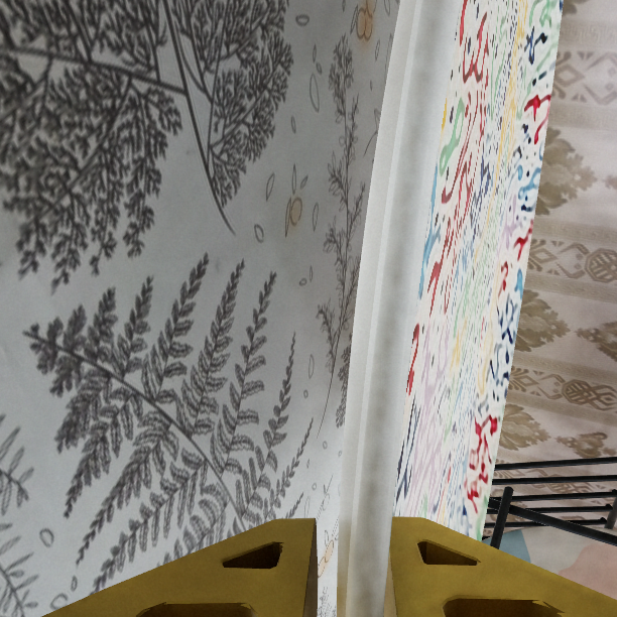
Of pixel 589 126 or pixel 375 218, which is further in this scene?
pixel 589 126

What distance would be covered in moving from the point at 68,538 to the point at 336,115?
138mm

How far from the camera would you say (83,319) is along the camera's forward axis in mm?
134

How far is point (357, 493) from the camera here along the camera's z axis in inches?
2.53

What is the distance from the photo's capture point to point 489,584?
0.239 feet

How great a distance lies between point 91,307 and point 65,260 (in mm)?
12

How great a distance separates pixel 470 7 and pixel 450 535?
0.084 meters

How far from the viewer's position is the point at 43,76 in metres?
0.114

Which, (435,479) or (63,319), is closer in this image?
(63,319)

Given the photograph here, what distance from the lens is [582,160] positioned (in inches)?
19.04

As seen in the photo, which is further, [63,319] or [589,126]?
[589,126]

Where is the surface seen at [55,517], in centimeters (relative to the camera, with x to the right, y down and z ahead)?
(-4.7, 3.9, 13.9)

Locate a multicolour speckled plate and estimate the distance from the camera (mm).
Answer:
[425, 272], 118 mm

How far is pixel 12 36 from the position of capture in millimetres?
107

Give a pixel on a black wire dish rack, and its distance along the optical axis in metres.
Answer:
[502, 506], 0.326 metres

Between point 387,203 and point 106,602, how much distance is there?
0.149ft

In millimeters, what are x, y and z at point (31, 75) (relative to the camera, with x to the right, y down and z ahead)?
(-41, -35, 112)

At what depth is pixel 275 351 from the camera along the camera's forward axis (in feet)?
0.709

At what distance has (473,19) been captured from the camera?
0.126 m
